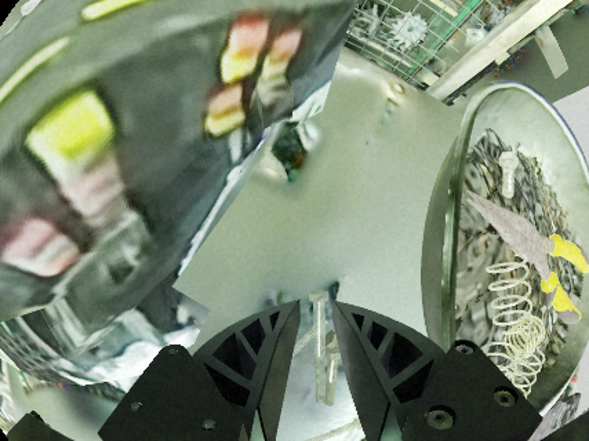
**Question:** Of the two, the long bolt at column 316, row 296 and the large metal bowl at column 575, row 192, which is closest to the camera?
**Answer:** The long bolt, it seems.

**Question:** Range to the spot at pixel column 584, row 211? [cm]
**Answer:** It's about 13.5 centimeters away.

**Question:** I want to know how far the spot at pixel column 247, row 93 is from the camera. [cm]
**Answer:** Close to 7.1 centimeters.

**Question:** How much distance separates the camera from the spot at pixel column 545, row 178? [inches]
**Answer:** Somewhere near 6.3 inches.

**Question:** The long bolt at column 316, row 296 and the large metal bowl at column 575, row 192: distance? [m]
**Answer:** Roughly 0.271 meters in a straight line.

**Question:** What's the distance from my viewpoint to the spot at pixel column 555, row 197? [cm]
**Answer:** That's 15.5 centimeters.

